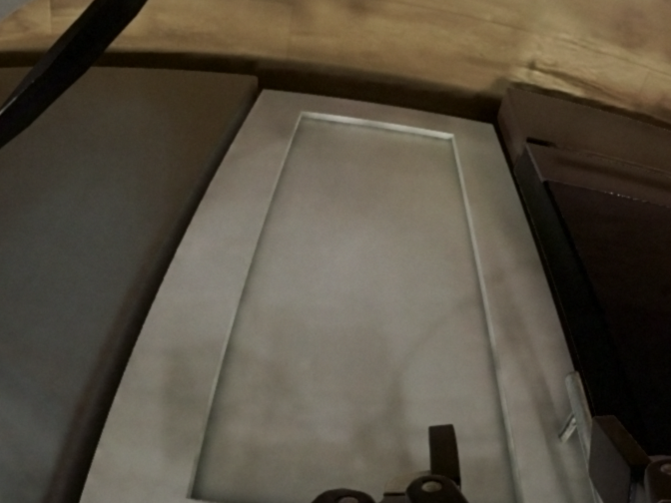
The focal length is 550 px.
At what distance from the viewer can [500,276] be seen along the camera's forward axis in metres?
0.416

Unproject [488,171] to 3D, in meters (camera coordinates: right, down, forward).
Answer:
(0.159, -0.087, 0.559)

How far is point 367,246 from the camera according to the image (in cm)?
44.1

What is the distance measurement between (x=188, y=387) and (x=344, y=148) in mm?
340

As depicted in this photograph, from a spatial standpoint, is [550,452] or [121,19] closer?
[121,19]

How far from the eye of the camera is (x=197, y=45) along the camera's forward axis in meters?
0.759

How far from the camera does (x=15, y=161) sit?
480 millimetres

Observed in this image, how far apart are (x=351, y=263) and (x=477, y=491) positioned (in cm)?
20.2

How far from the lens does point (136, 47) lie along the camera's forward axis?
76.4 cm

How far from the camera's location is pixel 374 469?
28.1 centimetres

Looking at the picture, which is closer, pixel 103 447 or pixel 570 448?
pixel 103 447

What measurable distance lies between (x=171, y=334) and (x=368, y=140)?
1.121ft

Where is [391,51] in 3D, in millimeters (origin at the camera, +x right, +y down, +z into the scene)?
(72, -285, 743)

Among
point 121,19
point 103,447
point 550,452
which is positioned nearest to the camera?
point 121,19

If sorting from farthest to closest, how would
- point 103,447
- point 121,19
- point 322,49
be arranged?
point 322,49 → point 103,447 → point 121,19

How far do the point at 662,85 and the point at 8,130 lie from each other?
2.824 feet

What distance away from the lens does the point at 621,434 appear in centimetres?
13.0

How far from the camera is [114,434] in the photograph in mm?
274

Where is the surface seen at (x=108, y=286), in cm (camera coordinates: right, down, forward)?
(-15.7, 2.1, 35.7)

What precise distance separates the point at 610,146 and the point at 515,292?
345 mm

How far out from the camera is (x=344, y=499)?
0.109 m

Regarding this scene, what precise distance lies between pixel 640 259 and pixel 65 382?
17.35 inches
